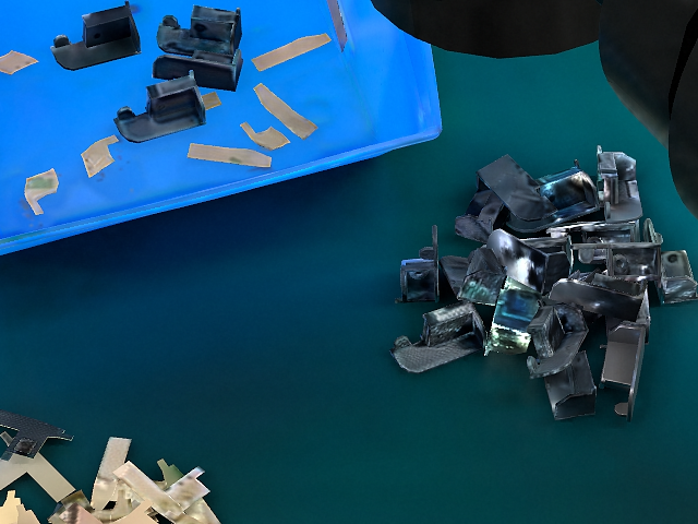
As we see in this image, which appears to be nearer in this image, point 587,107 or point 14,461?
point 14,461

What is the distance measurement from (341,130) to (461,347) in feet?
0.244

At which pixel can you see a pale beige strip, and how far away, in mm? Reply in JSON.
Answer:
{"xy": [133, 476], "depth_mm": 817}

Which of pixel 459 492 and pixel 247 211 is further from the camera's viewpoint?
pixel 247 211

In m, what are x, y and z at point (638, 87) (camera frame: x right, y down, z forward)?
(0.046, -0.028, 0.537)

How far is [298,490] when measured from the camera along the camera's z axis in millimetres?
821

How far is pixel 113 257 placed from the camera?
2.843ft

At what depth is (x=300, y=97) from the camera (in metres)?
0.891

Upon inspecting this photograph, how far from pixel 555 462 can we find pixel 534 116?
0.110 metres

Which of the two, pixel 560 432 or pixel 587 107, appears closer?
pixel 560 432

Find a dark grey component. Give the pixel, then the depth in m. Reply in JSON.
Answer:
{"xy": [178, 98], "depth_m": 0.880}

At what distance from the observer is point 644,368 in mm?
842

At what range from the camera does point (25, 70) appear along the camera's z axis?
0.898 meters

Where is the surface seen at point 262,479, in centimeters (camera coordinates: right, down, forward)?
(-2.1, 5.3, 82.4)

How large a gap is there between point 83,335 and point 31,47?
0.305 feet

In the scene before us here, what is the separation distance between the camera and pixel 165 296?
0.858 m

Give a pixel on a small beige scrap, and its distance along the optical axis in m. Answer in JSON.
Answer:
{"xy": [272, 138], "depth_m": 0.880}

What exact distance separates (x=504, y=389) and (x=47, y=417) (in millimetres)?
113

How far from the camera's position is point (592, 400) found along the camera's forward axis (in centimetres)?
82.8

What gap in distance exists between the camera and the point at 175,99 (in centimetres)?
88.0
